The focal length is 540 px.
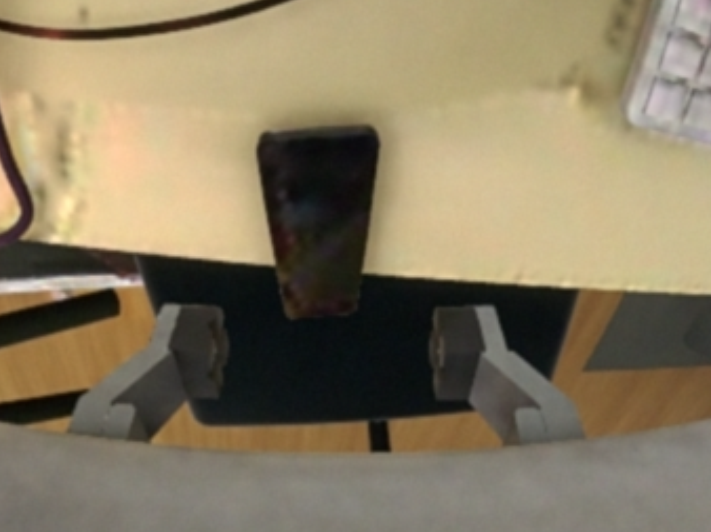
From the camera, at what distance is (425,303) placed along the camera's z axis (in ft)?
1.974

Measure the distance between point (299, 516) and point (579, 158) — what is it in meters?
0.171

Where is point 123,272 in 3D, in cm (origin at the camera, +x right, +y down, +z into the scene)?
(-49.3, 1.9, 108.5)

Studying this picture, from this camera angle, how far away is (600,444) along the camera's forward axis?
8.9 cm

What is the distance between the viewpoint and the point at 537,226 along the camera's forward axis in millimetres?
214

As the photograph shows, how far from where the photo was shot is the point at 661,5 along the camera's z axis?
0.150 meters

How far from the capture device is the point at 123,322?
1.201 m

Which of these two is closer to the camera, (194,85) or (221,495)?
(221,495)

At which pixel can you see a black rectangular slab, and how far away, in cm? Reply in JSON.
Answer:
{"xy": [333, 200], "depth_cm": 18.7}

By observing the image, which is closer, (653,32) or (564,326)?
(653,32)

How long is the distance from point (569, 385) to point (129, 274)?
3.896ft

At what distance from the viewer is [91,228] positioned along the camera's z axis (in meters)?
0.202

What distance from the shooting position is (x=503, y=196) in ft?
0.671

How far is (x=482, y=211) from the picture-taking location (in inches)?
8.19

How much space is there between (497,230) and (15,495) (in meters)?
0.188

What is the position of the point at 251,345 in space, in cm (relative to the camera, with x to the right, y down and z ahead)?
(-12.2, 9.5, 62.7)

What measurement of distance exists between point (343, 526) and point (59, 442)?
53 mm

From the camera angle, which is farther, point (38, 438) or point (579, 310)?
point (579, 310)
